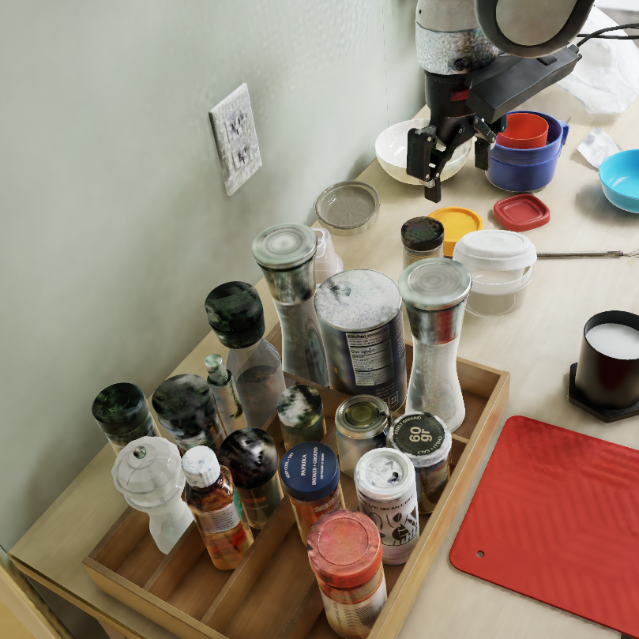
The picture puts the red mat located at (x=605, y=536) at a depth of 673mm.
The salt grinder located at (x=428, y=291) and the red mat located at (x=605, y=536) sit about 273mm from each other.
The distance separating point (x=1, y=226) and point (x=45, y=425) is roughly 214mm.
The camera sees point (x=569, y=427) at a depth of 764mm.
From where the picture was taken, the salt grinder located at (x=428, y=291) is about 642mm away.
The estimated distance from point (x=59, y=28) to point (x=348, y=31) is 503mm.
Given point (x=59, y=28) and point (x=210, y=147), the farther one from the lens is point (x=210, y=147).
